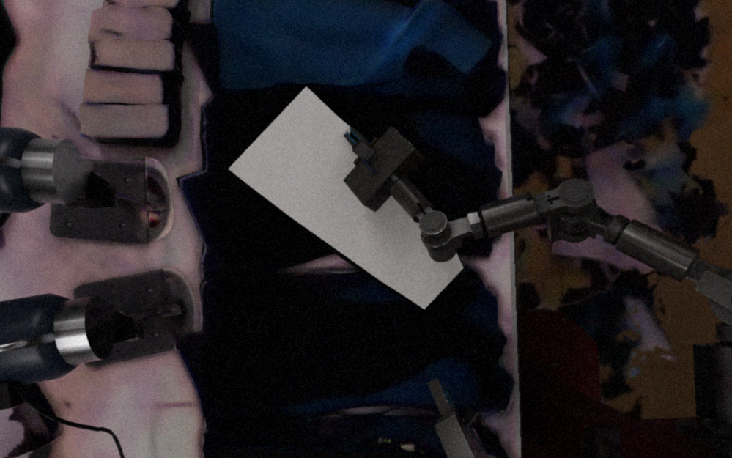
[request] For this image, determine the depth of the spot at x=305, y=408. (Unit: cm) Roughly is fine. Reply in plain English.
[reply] I'd say 115 cm.
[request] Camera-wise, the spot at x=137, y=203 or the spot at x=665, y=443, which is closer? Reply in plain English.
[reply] The spot at x=665, y=443 sits closer.
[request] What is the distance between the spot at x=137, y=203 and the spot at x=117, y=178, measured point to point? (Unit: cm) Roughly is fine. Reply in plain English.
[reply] It comes to 7 cm.
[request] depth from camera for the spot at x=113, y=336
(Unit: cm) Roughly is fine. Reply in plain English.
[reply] Its depth is about 83 cm.
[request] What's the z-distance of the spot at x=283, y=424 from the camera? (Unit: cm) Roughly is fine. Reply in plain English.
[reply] I'd estimate 115 cm.
